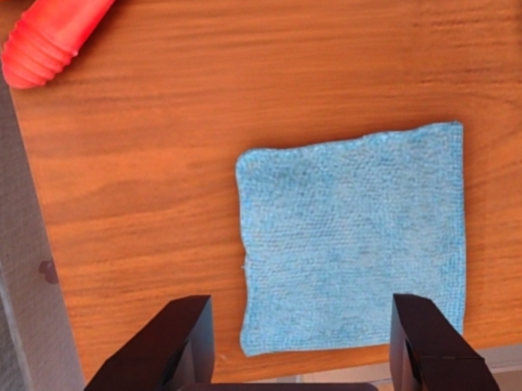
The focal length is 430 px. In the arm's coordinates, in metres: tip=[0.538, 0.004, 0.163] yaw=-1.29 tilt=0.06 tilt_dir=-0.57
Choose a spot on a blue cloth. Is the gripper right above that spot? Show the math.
Blue cloth: pixel (329, 236)
Going straight down, the gripper lands at: (302, 239)
Error right in the image ≈ 0.012 m
Error up in the image ≈ 0.002 m
Image right, in the arm's axes = (cos(yaw), sin(yaw)) = (cos(-1.29), sin(-1.29)) = (0.277, -0.961)
Image up, in the arm's axes = (-sin(yaw), cos(yaw)) = (0.961, 0.277)
Move = error right × image right + error up × image up = 0.012 × (0.277, -0.961) + 0.002 × (0.961, 0.277) = (0.005, -0.011) m
Goal = tip + move = (0.538, 0.004) + (0.005, -0.011) = (0.543, -0.007) m
Length of the move = √(0.005² + (-0.011)²) = 0.012 m
Lined up (within 0.02 m)? 0.012 < 0.02, so yes
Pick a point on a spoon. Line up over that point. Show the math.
Spoon: pixel (65, 32)
Going straight down, the gripper lands at: (302, 239)
Error right in the image ≈ -0.090 m
Error up in the image ≈ 0.088 m
Image right, in the arm's axes = (cos(yaw), sin(yaw)) = (cos(-1.29), sin(-1.29)) = (0.277, -0.961)
Image up, in the arm's axes = (-sin(yaw), cos(yaw)) = (0.961, 0.277)
Move = error right × image right + error up × image up = -0.090 × (0.277, -0.961) + 0.088 × (0.961, 0.277) = (0.060, 0.111) m
Goal = tip + move = (0.538, 0.004) + (0.060, 0.111) = (0.598, 0.115) m
Length of the move = √(0.060² + 0.111²) = 0.126 m
Lined up before the move (within 0.02 m)? 0.126 ≥ 0.02, so no
